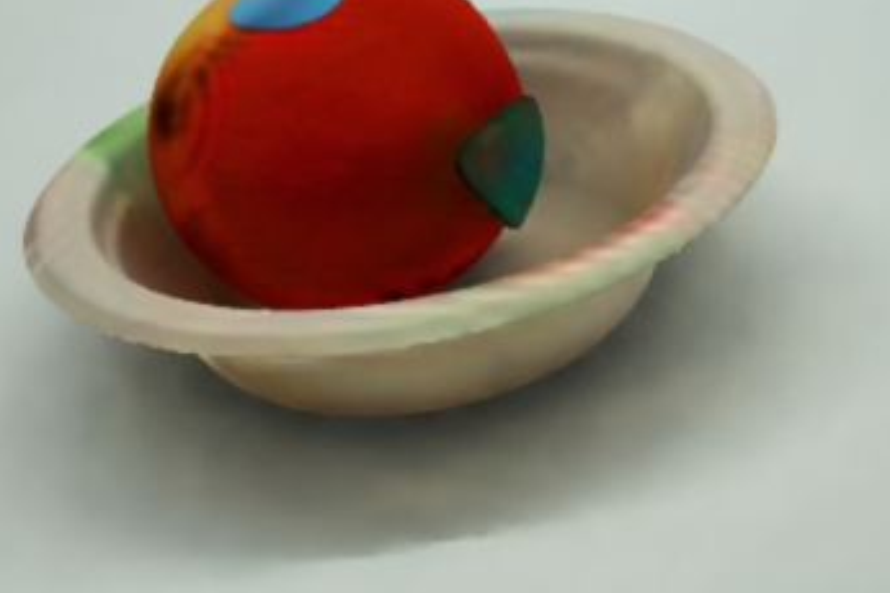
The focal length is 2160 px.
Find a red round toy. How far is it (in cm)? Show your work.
Location: (303, 186)
Opposite edges: (175, 233), (499, 41)
Size in pixels = √((499 - 175)² + (233 - 41)²) = 377 px
Actual size ≈ 7.9 cm
Distance = focal length × actual size / size in pixels = 2160 × 7.9 / 377 = 45.3 cm
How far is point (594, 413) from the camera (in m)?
0.42
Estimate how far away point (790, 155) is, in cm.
51.8
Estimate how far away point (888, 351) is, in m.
0.43
